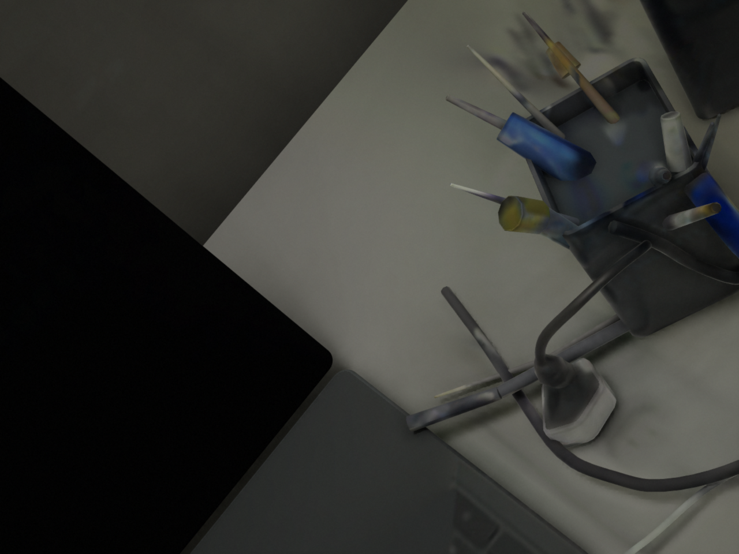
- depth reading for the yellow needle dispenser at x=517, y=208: 45 centimetres
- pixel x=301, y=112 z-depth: 81 centimetres
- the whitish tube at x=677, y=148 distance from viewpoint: 45 centimetres
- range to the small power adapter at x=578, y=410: 51 centimetres
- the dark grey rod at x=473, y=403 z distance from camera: 54 centimetres
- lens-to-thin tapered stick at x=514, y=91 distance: 51 centimetres
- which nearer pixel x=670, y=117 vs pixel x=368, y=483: pixel x=670, y=117
